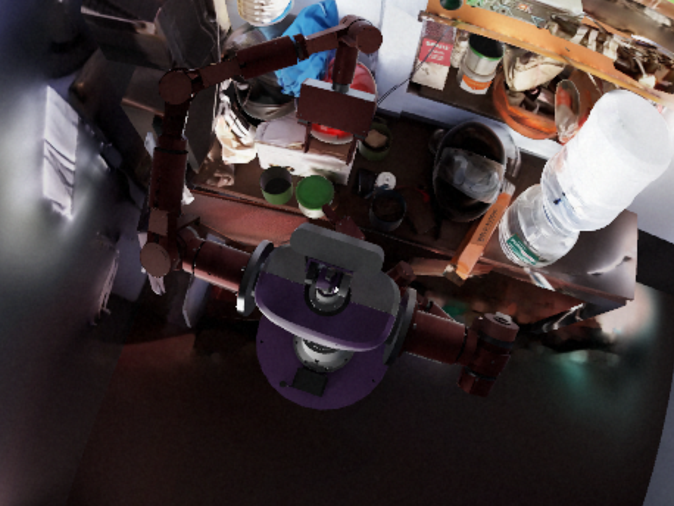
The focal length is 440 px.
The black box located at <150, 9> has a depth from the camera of 87.7 cm.
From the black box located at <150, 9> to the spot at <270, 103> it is 46.9 cm.
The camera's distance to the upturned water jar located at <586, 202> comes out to 96.5 cm.
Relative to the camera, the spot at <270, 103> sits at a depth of 125.2 cm.
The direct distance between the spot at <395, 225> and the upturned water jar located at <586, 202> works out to 59.5 cm.
